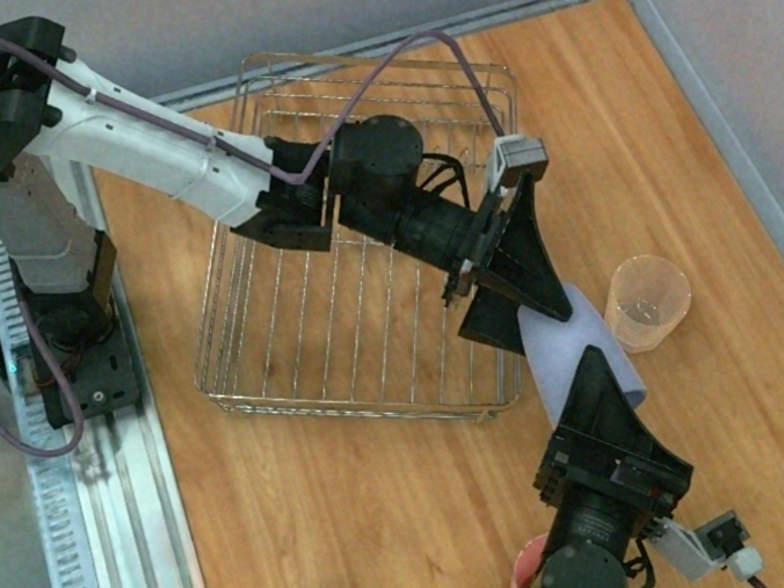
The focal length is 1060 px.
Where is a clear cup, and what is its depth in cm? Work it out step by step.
Location: (639, 302)
Endpoints: (614, 272), (672, 330)
Span in pixels = sqrt((672 - 614)^2 + (330 - 272)^2) = 82 px
True span: about 8.3 cm
Distance from the camera = focal length * true span / span in pixels = 1060 * 8.3 / 82 = 107.3 cm
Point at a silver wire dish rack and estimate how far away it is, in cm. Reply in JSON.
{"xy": [255, 400], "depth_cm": 97.8}
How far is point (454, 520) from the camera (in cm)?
104.7
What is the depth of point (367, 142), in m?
0.81
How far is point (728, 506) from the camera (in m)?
1.08
